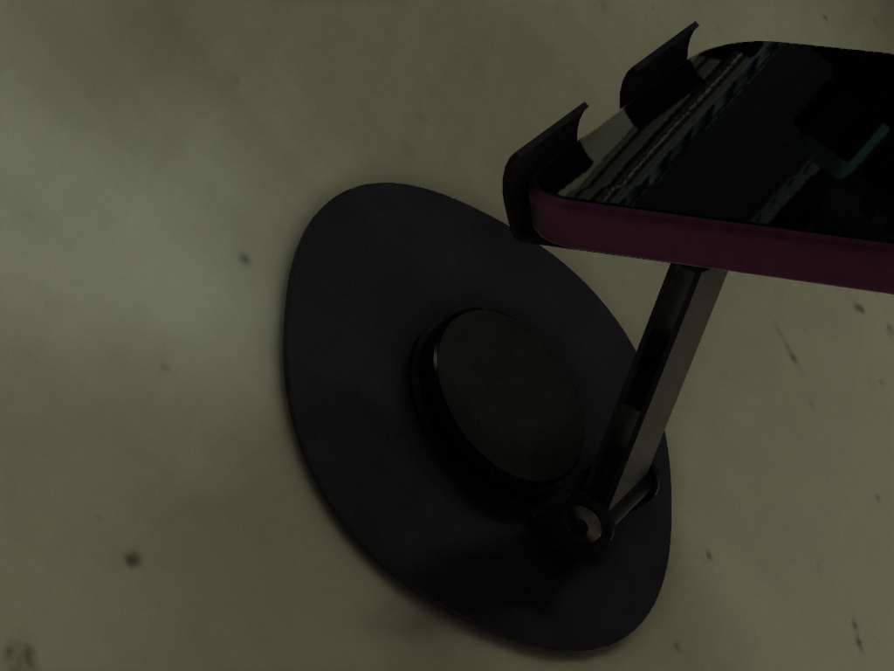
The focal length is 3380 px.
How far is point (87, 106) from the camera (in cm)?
54.1
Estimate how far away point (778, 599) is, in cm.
59.6
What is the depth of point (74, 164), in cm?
53.3
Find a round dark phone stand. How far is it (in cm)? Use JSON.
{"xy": [410, 313], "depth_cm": 56.5}
